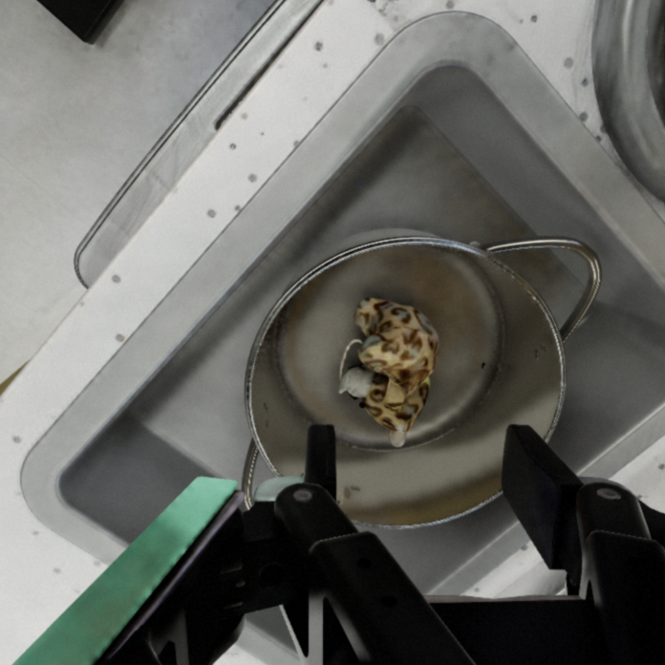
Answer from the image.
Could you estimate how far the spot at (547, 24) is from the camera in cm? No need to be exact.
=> 18 centimeters from the camera.
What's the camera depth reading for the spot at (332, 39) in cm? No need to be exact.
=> Its depth is about 18 centimeters.
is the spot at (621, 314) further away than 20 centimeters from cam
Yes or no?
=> yes
